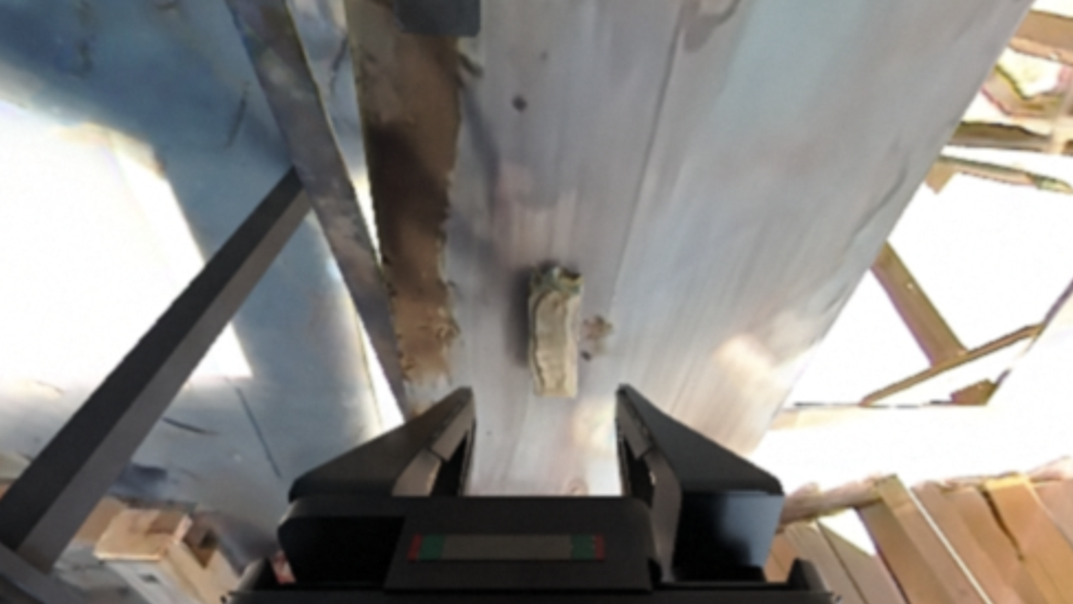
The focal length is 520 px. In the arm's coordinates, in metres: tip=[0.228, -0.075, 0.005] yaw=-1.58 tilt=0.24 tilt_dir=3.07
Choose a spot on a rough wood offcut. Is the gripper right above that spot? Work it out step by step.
Rough wood offcut: at (556, 358)
Where the gripper would land: (550, 350)
Offset right in the image ≈ 0.003 m
Offset up in the image ≈ -0.005 m
Image right, in the arm's axes = (cos(yaw), sin(yaw)) = (cos(-1.58), sin(-1.58)) = (-0.009, -1.000)
Image up, in the arm's axes = (-sin(yaw), cos(yaw)) = (1.000, -0.009)
Move = offset right × image right + offset up × image up = 0.003 × (-0.009, -1.000) + (-0.005) × (1.000, -0.009) = (-0.005, -0.003) m
New position = tip + move = (0.228, -0.075) + (-0.005, -0.003) = (0.223, -0.078) m
Length of the move = √((-0.005)² + (-0.003)²) = 0.006 m
Lined up (within 0.02 m)? 0.006 < 0.02, so yes
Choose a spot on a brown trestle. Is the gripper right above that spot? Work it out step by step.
Brown trestle: at (1016, 367)
Where the gripper would land: (550, 350)
Offset right in the image ≈ 0.359 m
Offset up in the image ≈ -0.155 m
Image right, in the arm's axes = (cos(yaw), sin(yaw)) = (cos(-1.58), sin(-1.58)) = (-0.009, -1.000)
Image up, in the arm's axes = (-sin(yaw), cos(yaw)) = (1.000, -0.009)
Move = offset right × image right + offset up × image up = 0.359 × (-0.009, -1.000) + (-0.155) × (1.000, -0.009) = (-0.158, -0.358) m
New position = tip + move = (0.228, -0.075) + (-0.158, -0.358) = (0.070, -0.433) m
Length of the move = √((-0.158)² + (-0.358)²) = 0.391 m
Lined up (within 0.02 m)? 0.391 ≥ 0.02, so no
